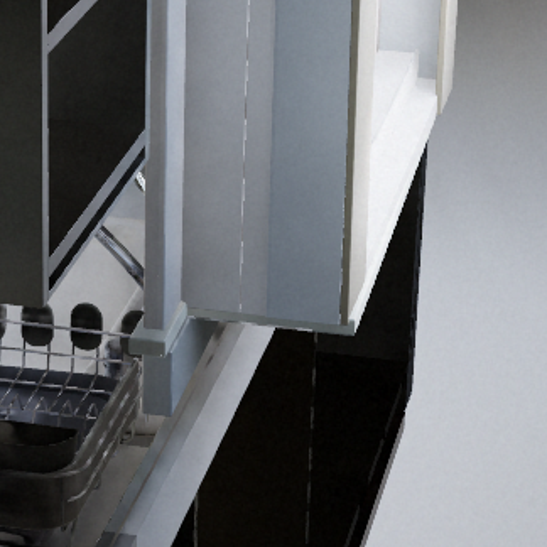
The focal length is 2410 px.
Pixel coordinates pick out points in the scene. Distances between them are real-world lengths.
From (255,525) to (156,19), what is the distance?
4.979 ft

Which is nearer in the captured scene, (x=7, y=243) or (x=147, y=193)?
(x=7, y=243)

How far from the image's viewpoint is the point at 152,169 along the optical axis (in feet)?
8.017

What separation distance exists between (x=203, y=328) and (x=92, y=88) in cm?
41.0

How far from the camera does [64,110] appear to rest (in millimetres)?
2369

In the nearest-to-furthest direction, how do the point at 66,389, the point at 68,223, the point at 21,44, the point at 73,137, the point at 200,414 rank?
the point at 21,44 → the point at 68,223 → the point at 73,137 → the point at 200,414 → the point at 66,389

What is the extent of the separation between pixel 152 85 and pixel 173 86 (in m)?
0.031

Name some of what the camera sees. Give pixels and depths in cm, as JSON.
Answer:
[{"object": "dish rack utensil holder", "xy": [32, 449], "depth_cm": 251.3}]

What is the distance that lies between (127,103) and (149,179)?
0.393 feet

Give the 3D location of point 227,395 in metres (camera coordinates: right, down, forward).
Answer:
(-0.055, 0.145, 2.861)

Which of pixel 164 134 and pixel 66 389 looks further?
pixel 66 389

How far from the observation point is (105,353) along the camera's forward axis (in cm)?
293.7

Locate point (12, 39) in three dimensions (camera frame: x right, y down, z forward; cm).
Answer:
(-21.2, -19.0, 196.5)

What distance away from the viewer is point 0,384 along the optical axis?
114.84 inches

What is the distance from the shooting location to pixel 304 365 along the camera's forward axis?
142.76 inches

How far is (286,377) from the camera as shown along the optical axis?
364.0 centimetres

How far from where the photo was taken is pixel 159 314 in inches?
98.65

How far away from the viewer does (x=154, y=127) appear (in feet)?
7.957
